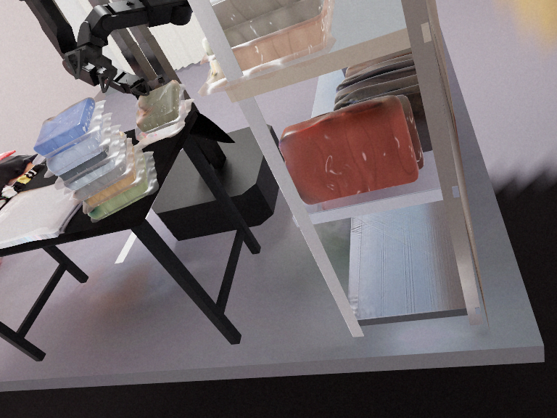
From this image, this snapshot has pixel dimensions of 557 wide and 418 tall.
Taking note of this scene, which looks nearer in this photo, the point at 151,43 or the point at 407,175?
the point at 407,175

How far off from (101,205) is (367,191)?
2.515ft

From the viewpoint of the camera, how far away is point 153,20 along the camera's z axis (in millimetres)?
1425

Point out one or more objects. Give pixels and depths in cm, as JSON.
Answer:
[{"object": "bagged gray garment", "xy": [80, 193], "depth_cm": 123.2}, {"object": "bagged red-orange clothes", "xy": [321, 152], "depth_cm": 103.8}, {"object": "bagged olive garment", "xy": [170, 105], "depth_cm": 156.1}, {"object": "bagged blue garment", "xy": [74, 128], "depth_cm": 113.9}]

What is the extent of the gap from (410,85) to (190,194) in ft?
4.378

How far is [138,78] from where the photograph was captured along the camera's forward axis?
171.0 cm

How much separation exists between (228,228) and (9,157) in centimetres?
102.8

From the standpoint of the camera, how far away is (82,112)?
1.211 metres

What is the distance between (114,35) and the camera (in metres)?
1.833

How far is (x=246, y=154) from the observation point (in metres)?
2.242

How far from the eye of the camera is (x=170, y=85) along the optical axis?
165.7 cm

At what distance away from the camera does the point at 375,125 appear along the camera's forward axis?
0.973 meters

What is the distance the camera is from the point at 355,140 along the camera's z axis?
3.301 feet

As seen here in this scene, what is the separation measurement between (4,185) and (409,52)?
1605mm

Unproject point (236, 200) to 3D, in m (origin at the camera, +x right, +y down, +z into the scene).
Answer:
(-0.198, -0.039, 2.033)

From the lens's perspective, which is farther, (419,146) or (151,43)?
(151,43)

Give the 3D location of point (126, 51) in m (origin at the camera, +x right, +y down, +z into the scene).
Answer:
(-0.656, -0.678, 1.876)

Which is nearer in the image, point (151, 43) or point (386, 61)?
point (386, 61)
